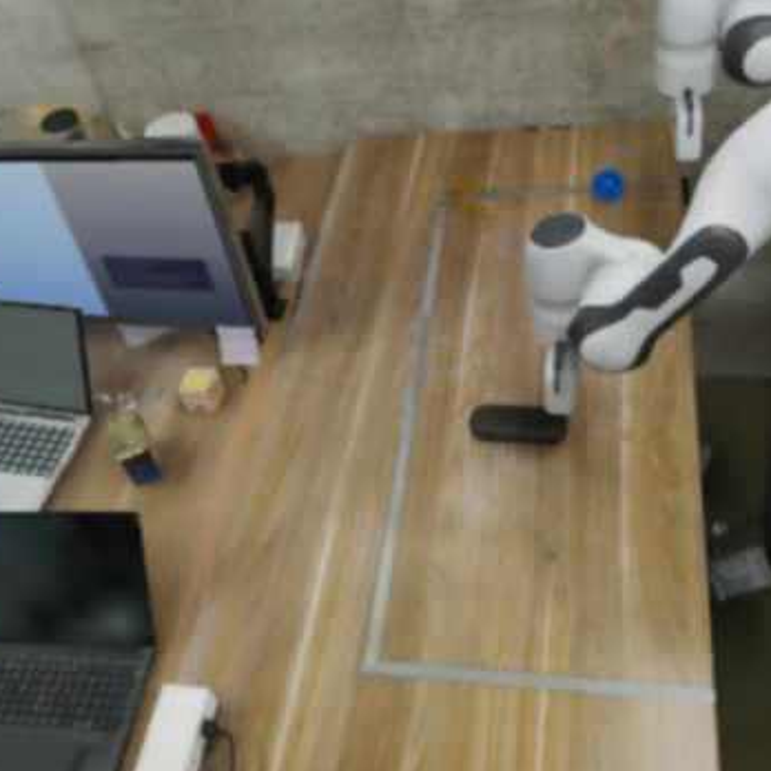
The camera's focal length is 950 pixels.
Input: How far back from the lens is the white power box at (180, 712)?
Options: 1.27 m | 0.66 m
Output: 1.27 m
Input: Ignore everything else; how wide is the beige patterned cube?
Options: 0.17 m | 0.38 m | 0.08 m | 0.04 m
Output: 0.08 m
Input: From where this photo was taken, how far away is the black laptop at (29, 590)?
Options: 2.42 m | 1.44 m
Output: 1.44 m
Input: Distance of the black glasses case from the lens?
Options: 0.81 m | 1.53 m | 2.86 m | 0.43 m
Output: 1.53 m
